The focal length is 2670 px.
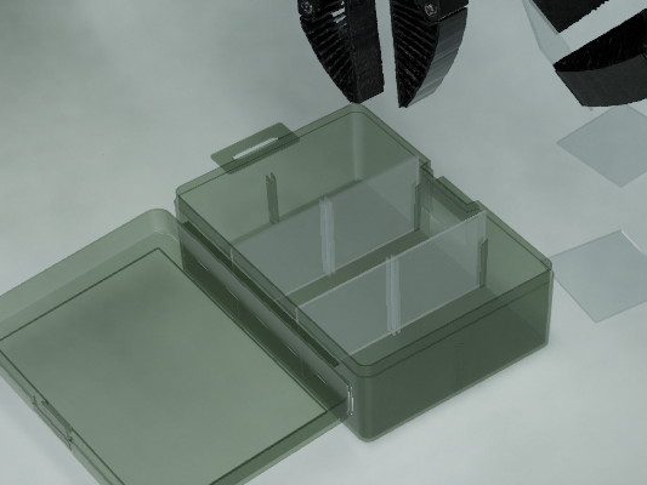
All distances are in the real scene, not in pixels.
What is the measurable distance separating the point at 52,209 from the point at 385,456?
0.800ft

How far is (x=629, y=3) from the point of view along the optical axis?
147.7cm

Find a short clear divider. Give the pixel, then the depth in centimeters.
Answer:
(551, 50), 120.4 centimeters

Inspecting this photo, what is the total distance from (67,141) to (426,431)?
0.28 m

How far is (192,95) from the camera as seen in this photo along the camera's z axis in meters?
1.43

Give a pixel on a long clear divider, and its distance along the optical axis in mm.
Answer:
[318, 234], 1293 mm

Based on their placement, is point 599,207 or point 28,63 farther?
point 28,63

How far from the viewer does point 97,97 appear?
4.686 feet

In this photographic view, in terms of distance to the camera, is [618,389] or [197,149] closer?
[618,389]

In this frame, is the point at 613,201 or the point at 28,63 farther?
the point at 28,63

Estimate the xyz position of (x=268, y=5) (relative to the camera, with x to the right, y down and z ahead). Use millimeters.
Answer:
(-30, -132, 1485)

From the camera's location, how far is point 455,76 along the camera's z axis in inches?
56.40

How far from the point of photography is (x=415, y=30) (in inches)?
47.25

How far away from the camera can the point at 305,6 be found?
122.6cm

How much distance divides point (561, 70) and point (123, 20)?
1.197 feet

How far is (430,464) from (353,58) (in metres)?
0.19

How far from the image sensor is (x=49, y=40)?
57.75 inches

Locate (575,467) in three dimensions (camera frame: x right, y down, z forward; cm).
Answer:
(11.5, 10.3, 121.7)

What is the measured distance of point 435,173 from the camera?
4.506ft
